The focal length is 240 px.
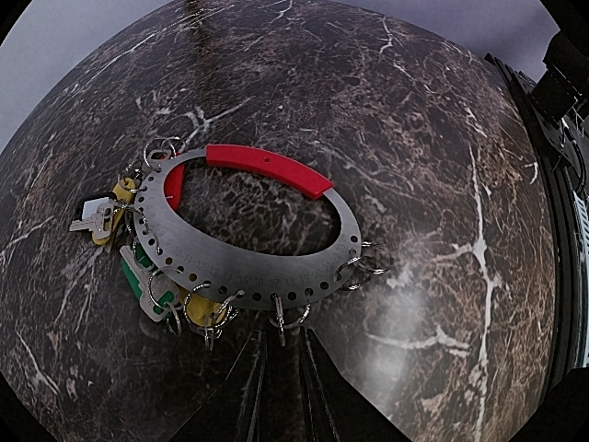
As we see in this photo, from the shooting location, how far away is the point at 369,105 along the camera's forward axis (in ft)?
0.596

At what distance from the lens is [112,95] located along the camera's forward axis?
7.38 inches

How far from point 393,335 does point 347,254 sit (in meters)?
0.052

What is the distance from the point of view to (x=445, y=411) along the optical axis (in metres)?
0.092

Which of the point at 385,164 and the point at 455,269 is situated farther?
the point at 385,164

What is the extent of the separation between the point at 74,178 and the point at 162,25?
12.50 inches

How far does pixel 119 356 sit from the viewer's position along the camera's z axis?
9.8cm

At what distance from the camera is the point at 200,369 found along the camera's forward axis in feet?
0.332

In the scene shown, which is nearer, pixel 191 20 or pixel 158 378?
pixel 158 378

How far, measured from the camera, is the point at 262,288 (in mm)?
106

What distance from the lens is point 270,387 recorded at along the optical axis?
100mm

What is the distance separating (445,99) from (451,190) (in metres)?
0.123

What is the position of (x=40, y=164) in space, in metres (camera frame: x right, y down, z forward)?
(-0.270, -0.060, 0.151)

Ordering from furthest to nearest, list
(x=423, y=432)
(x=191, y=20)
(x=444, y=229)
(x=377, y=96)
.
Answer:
(x=191, y=20)
(x=377, y=96)
(x=444, y=229)
(x=423, y=432)

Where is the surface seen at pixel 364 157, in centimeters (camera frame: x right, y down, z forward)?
(4.8, -4.3, 15.7)

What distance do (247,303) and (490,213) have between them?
0.599 feet

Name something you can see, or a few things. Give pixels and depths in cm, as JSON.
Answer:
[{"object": "keyring", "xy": [221, 263], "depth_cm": 11.0}]

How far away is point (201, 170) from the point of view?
148 millimetres
